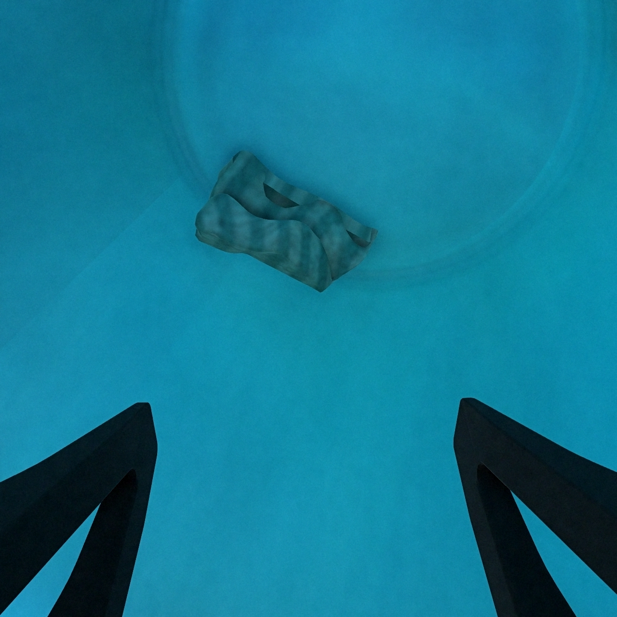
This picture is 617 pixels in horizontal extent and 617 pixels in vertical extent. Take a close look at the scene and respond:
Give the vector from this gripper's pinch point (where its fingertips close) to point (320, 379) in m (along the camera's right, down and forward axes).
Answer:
(0.007, 0.014, 0.166)

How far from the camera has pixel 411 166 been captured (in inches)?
11.37

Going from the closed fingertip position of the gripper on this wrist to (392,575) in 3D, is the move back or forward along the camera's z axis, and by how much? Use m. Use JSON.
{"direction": "forward", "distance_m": 0.088}

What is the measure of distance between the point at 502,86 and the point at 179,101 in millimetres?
178

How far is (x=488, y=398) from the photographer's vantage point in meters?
0.240

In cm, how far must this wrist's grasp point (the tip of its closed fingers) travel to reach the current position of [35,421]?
13.5

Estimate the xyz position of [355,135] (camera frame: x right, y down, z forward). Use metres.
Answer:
(0.026, -0.098, 0.284)

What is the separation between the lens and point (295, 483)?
0.773 feet

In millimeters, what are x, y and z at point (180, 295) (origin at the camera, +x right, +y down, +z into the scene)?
(-71, -7, 276)

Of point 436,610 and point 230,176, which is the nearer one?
point 436,610

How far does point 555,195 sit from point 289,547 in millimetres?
229

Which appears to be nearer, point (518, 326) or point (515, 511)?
point (515, 511)

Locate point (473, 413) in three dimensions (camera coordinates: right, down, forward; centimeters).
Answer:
(3.4, 2.2, 10.3)

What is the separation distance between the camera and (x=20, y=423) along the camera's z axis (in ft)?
0.627

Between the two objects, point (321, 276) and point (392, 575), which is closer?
point (392, 575)

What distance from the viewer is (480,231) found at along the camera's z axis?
0.306m

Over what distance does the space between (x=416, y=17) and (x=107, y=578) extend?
260 millimetres

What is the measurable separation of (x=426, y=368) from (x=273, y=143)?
0.517 ft

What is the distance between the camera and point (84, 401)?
21.4 centimetres

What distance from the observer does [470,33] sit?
24.4 centimetres

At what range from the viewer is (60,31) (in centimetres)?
19.6

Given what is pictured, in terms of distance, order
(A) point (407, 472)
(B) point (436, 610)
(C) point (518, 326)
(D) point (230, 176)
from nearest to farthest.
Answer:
(B) point (436, 610), (A) point (407, 472), (C) point (518, 326), (D) point (230, 176)

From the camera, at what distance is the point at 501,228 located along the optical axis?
302 mm

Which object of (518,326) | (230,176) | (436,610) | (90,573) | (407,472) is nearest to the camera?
(90,573)

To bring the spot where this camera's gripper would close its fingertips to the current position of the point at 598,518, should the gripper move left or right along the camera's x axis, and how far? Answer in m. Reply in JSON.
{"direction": "right", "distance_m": 0.037}

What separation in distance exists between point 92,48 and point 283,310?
0.168 meters

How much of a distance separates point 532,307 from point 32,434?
23.5cm
